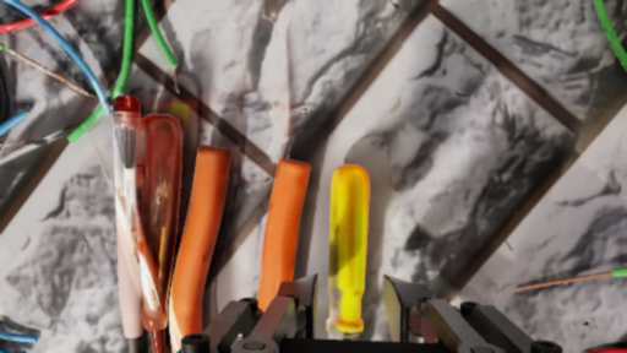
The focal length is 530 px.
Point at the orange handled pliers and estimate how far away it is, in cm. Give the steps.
Location: (205, 211)
Edge pixels: (180, 246), (212, 252)
Apparent size = √((212 - 180)² + (252 - 246)²) = 33 px
Actual size ≈ 1.4 cm
Distance from the camera = focal length · actual size / apparent size = 530 · 1.4 / 33 = 22.5 cm
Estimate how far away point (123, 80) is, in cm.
23.8
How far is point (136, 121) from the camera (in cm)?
23.5
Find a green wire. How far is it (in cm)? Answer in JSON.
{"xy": [150, 16], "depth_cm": 23.2}
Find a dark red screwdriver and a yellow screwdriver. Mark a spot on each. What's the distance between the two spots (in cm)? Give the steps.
Dark red screwdriver: at (153, 244), depth ≈ 23.1 cm
Yellow screwdriver: at (341, 288), depth ≈ 23.1 cm
Difference in the image plane ≈ 8.4 cm
Depth difference = 23.1 - 23.1 = 0.0 cm
Straight-line distance = √(difference in the image plane² + depth difference²) = √(8.4² + 0.0²) = 8.4 cm
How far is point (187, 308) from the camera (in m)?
0.236
